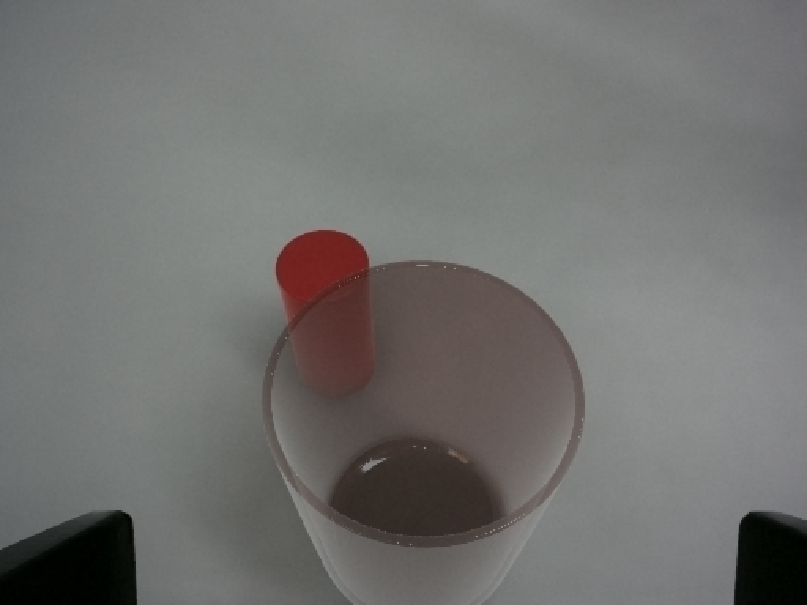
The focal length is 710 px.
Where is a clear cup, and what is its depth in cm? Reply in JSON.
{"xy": [396, 393], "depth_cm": 21.0}
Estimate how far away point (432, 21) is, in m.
0.382
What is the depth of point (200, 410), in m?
0.246
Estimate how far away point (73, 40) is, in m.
0.371
